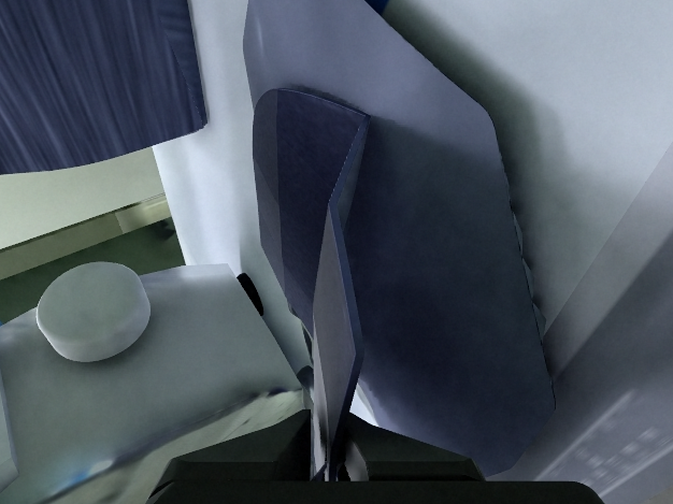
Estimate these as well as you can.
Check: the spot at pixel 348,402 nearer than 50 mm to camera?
Nope
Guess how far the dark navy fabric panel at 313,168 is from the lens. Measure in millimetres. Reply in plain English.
It's 169 mm away.
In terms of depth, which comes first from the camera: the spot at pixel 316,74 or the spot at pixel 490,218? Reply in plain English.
I'd say the spot at pixel 490,218.
